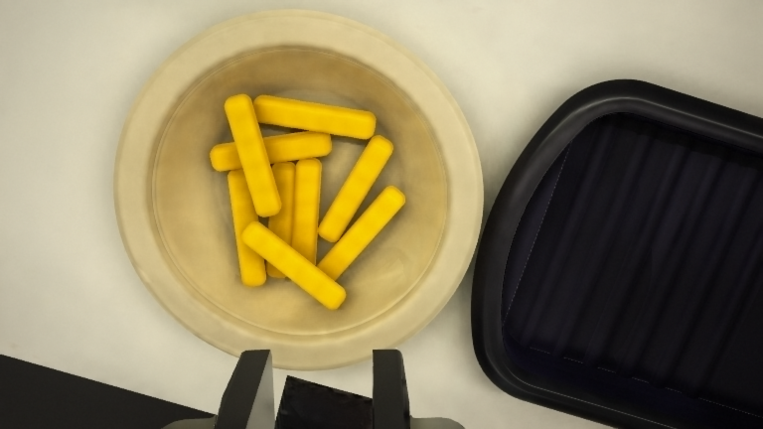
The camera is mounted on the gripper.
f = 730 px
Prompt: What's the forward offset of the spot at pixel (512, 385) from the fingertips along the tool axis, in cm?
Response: Approximately 14.2 centimeters

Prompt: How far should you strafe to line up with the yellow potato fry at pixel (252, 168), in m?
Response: Left: 0.043 meters

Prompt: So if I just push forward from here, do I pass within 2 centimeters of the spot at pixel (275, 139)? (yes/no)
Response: No

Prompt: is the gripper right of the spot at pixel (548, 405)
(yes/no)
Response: No

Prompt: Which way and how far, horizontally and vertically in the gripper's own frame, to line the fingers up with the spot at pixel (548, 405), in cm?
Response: Right: 9.2 centimeters / down: 9.3 centimeters

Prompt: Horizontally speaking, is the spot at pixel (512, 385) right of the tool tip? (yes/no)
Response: Yes

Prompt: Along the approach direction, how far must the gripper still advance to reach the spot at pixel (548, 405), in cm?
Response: Approximately 14.3 centimeters

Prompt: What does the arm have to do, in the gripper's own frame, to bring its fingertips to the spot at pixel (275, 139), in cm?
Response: Left: 3.4 centimeters / up: 2.8 centimeters / forward: 16.8 centimeters

